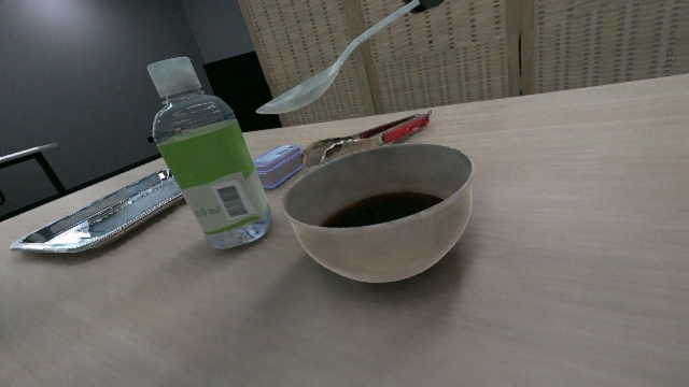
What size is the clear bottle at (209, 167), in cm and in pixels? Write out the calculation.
Physical size ≈ 13.0 cm
Endpoints: (181, 92), (239, 244)
Size in pixels = √((239 - 181)² + (244 - 92)²) = 163 px
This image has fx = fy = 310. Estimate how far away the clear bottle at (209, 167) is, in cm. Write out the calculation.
Distance from the camera = focal length · physical size / size in pixels = 310 · 13.0 / 163 = 24.7 cm
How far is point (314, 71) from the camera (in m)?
1.276
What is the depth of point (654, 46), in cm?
67.6
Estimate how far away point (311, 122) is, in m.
1.413
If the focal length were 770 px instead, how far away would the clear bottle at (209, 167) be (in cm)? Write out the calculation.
Distance from the camera = focal length · physical size / size in pixels = 770 · 13.0 / 163 = 61.4 cm
